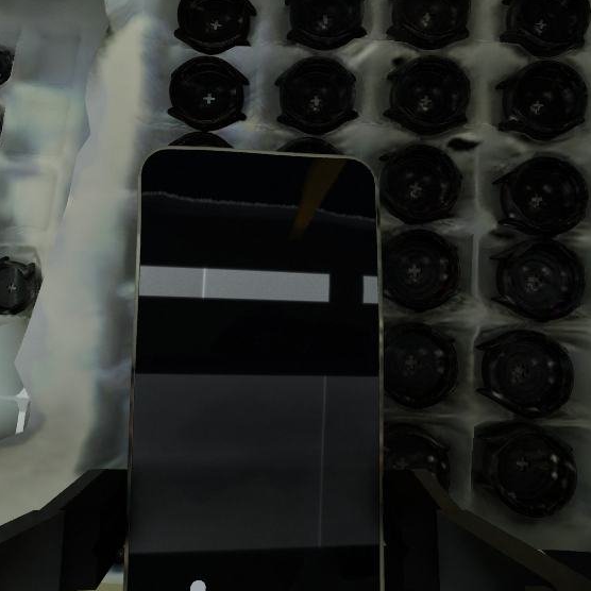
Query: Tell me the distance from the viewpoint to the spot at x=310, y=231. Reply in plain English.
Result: The camera is 7.1 centimetres from the spot at x=310, y=231.
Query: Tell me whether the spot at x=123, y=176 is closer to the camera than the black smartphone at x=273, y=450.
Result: No
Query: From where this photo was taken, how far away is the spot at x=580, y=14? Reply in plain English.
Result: It's 14.5 centimetres away.
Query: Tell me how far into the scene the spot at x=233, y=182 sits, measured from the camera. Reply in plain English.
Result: Around 6.9 centimetres.
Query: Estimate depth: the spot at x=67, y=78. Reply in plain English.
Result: That's 20.9 centimetres.
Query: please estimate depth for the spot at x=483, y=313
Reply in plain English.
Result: Approximately 13.8 centimetres.
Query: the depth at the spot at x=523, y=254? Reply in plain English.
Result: Depth: 14.6 centimetres.
